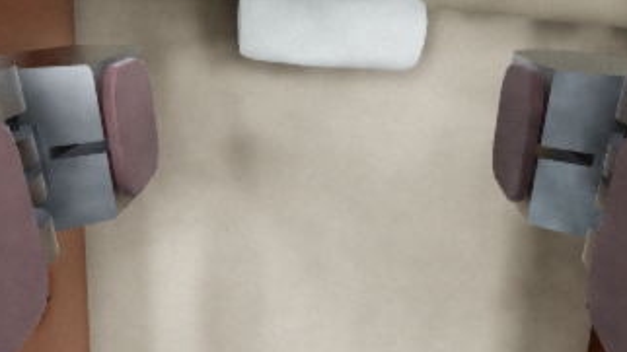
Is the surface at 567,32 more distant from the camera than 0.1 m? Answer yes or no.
Yes
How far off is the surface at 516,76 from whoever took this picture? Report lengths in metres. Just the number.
0.121
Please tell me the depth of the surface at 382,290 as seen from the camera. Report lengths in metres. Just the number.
0.274
